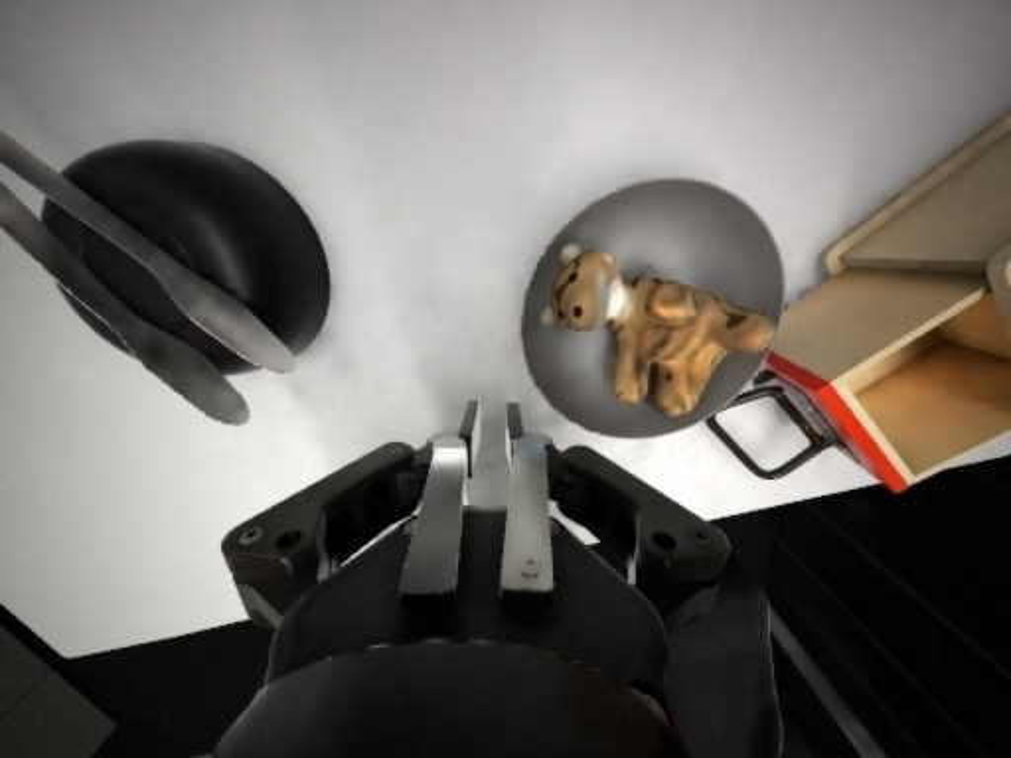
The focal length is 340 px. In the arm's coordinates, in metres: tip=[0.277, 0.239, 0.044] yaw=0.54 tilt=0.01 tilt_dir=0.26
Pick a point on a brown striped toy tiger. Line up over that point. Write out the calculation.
Brown striped toy tiger: at (696, 346)
Spot straight below the gripper: (496, 351)
Offset right in the picture ≈ 0.140 m
Offset up in the picture ≈ 0.020 m
Picture right, in the arm's axes = (cos(yaw), sin(yaw)) = (cos(0.54), sin(0.54)) = (0.858, 0.514)
Picture up, in the arm's axes = (-sin(yaw), cos(yaw)) = (-0.514, 0.858)
Move = offset right × picture right + offset up × picture up = 0.140 × (0.858, 0.514) + 0.020 × (-0.514, 0.858) = (0.110, 0.089) m
Target = tip + move = (0.277, 0.239) + (0.110, 0.089) = (0.387, 0.328) m
Distance to move = √(0.110² + 0.089²) = 0.141 m
Lined up to begin with (within 0.02 m)? 0.141 ≥ 0.02, so no
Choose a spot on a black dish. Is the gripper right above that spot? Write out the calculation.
Black dish: at (237, 229)
Spot straight below the gripper: (496, 351)
Offset right in the picture ≈ -0.156 m
Offset up in the picture ≈ 0.095 m
Picture right, in the arm's axes = (cos(yaw), sin(yaw)) = (cos(0.54), sin(0.54)) = (0.858, 0.514)
Picture up, in the arm's axes = (-sin(yaw), cos(yaw)) = (-0.514, 0.858)
Move = offset right × picture right + offset up × picture up = -0.156 × (0.858, 0.514) + 0.095 × (-0.514, 0.858) = (-0.183, 0.001) m
Target = tip + move = (0.277, 0.239) + (-0.183, 0.001) = (0.094, 0.240) m
Distance to move = √((-0.183)² + 0.001²) = 0.183 m
Lined up (within 0.02 m)? 0.183 ≥ 0.02, so no
